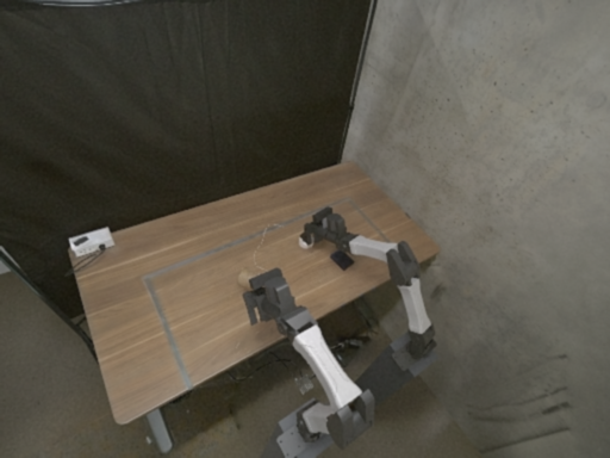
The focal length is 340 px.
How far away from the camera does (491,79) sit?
1.244 metres

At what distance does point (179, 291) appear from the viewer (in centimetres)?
129.3

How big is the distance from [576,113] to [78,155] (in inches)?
62.24

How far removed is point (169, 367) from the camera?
111.5cm

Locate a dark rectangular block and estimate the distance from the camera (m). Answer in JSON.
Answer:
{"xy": [342, 260], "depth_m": 1.500}

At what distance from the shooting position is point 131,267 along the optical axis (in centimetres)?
132.3

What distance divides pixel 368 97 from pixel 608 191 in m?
1.089

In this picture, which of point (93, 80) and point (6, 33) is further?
point (93, 80)

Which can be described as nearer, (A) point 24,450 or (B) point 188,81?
(B) point 188,81

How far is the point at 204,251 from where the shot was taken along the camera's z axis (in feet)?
4.694

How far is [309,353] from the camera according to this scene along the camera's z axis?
2.543 ft

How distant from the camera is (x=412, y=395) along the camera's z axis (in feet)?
6.751

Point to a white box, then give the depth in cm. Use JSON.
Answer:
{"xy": [97, 241], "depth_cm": 131.8}

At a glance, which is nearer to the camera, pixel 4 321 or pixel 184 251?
pixel 184 251

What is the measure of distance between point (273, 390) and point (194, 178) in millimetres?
1278

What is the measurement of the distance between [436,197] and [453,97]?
0.447 m

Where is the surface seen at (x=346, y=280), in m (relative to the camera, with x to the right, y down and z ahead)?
(0.177, 0.223, 1.457)

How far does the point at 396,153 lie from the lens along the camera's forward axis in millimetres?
1725

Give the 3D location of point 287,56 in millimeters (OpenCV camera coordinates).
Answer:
(-66, -658, 1296)
